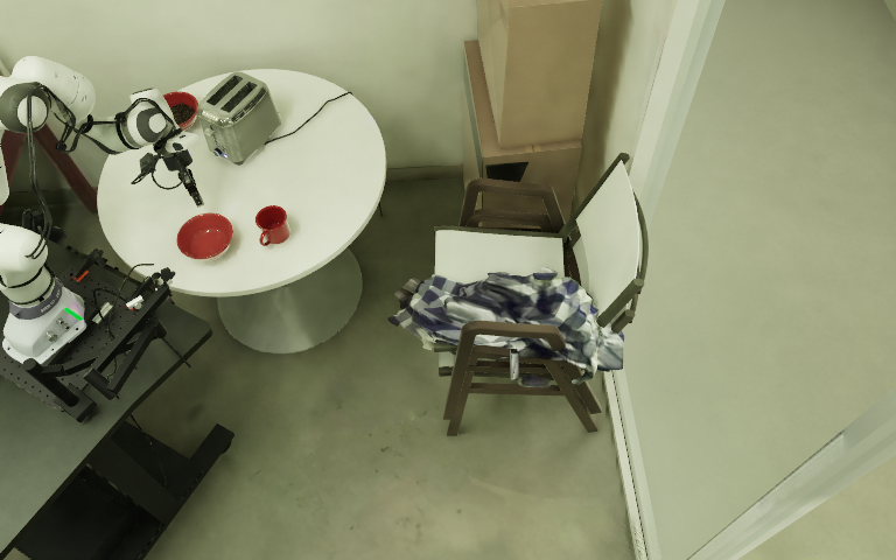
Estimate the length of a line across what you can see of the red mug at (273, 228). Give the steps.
Real span: about 11.8 cm
Edges: (269, 205), (276, 244)
Span in pixels = sqrt((276 - 269)^2 + (244 - 205)^2) = 40 px
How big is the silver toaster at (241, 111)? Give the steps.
Real span: about 27.3 cm
Edges: (207, 146), (267, 86)
Span in pixels = sqrt((267 - 207)^2 + (146 - 86)^2) = 85 px
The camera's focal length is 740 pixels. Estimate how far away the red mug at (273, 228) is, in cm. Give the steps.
Depth = focal length * real span / span in pixels = 740 * 11.8 / 40 = 218.3 cm
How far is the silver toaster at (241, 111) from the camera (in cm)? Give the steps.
Depth = focal length * real span / span in pixels = 740 * 27.3 / 85 = 237.7 cm
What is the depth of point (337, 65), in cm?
270.2
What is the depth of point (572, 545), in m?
2.434
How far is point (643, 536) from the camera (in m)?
2.442
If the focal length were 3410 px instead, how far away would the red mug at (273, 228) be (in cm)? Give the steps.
Depth = focal length * real span / span in pixels = 3410 * 11.8 / 40 = 1006.0 cm
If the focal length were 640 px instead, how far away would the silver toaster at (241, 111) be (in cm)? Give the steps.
Depth = focal length * real span / span in pixels = 640 * 27.3 / 85 = 205.6 cm
